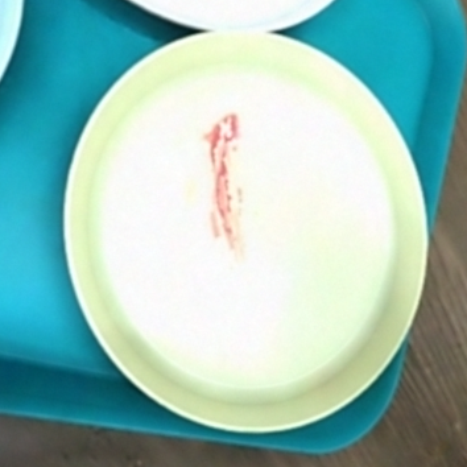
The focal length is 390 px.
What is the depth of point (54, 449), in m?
0.160
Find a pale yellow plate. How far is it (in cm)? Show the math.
Position in the image: (244, 156)
Edges: (246, 30), (246, 431)
Apparent span = 431 - 30 = 401 px
True span ~ 18.3 cm
Depth = focal length * true span / apparent span = 390 * 18.3 / 401 = 17.8 cm
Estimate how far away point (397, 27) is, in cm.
25.5
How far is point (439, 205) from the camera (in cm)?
27.0
